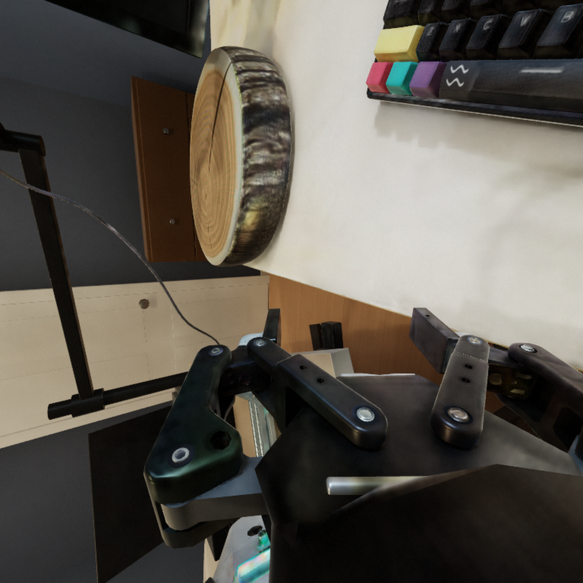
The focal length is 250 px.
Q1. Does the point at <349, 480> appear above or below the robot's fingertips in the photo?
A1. below

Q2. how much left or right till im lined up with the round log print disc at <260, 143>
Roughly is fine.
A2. 0.08 m left

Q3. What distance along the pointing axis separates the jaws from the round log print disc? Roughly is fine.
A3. approx. 0.23 m

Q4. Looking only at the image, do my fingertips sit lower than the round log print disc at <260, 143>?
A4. yes

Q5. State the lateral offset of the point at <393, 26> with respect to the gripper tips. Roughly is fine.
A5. 0.04 m right

